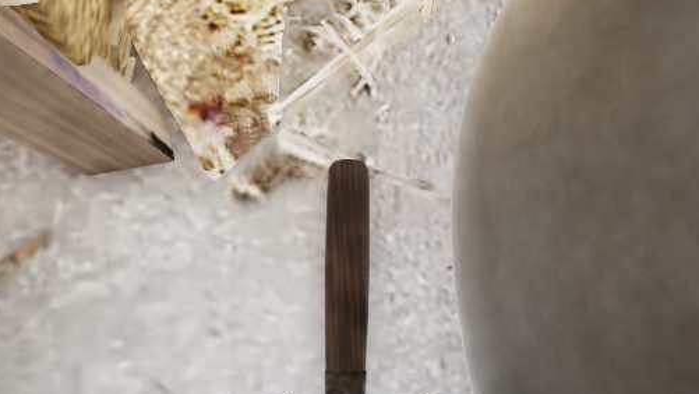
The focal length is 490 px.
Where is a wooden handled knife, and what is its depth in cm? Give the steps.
Location: (339, 305)
Edges: (325, 307), (368, 308)
Size in pixels = sqrt((368 - 325)^2 + (308 - 307)^2) = 43 px
Real size: about 2.4 cm
Distance = focal length * real size / size in pixels = 490 * 2.4 / 43 = 27.3 cm
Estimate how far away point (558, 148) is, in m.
0.147
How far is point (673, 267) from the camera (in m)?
0.113
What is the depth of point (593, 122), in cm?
13.4
